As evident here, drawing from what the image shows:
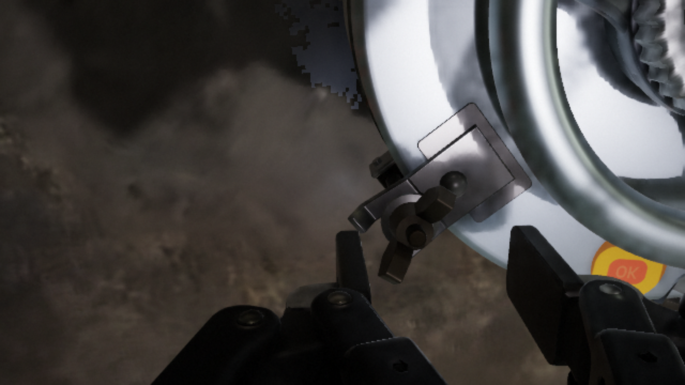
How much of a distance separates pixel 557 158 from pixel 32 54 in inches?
23.06

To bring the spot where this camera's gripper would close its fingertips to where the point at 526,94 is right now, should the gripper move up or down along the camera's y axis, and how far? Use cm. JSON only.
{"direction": "up", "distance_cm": 4.3}

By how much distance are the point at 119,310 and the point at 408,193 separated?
582mm

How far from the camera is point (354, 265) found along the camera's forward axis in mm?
142

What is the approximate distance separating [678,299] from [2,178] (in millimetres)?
640

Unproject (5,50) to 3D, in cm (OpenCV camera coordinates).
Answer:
(-33.6, -14.1, 59.5)

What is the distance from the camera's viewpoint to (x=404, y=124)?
20.2cm

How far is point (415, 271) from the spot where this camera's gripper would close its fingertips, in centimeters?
52.5

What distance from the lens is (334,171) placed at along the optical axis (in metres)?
0.646

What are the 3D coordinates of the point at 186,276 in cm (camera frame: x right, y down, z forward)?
(-17.8, 9.6, 68.0)

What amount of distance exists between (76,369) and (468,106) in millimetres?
673

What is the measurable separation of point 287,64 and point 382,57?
0.428 metres

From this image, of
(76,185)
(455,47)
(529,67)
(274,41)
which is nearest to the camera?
(529,67)

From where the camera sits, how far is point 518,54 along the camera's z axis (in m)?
0.150

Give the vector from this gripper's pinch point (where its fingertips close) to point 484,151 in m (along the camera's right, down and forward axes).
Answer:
(0.022, -0.032, 0.030)

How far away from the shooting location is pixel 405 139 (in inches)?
8.01

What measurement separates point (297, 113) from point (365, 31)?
1.435ft

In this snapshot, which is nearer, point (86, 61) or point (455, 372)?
point (86, 61)

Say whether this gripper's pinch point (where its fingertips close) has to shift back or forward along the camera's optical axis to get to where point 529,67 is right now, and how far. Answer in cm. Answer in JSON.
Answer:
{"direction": "back", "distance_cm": 2.0}

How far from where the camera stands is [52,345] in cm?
70.3

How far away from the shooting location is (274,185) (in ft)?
2.129

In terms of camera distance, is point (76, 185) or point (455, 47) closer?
point (455, 47)

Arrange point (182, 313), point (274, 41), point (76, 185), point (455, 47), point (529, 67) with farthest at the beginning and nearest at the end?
point (182, 313) > point (76, 185) > point (274, 41) > point (455, 47) > point (529, 67)

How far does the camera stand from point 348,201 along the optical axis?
0.658 m

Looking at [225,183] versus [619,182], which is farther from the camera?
[225,183]

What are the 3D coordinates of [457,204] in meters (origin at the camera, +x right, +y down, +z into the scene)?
(0.040, 0.004, 0.207)

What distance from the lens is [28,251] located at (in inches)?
26.14
